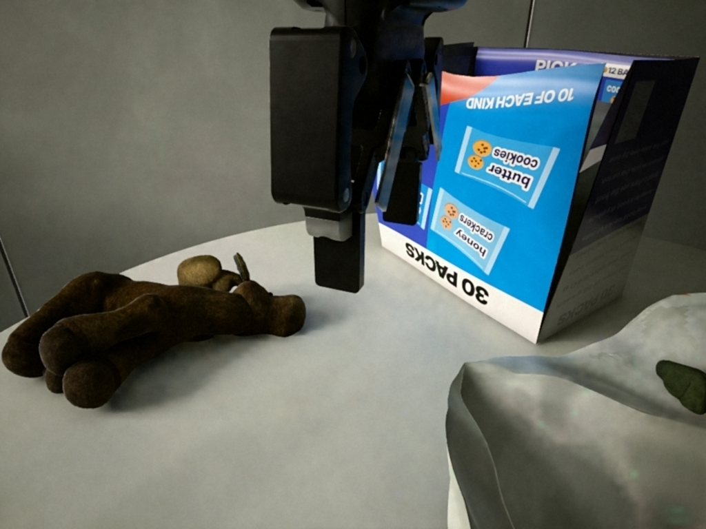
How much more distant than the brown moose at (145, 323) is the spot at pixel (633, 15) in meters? My estimate is 0.55m.
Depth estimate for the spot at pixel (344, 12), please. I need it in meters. Roughly 0.16m from the viewpoint.
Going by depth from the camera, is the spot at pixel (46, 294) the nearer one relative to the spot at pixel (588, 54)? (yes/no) no
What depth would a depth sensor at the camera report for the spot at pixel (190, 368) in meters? Maybe 0.36m.
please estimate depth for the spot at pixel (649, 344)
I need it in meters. Depth: 0.26m.
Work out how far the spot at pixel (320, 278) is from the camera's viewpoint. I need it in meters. Close to 0.20m.
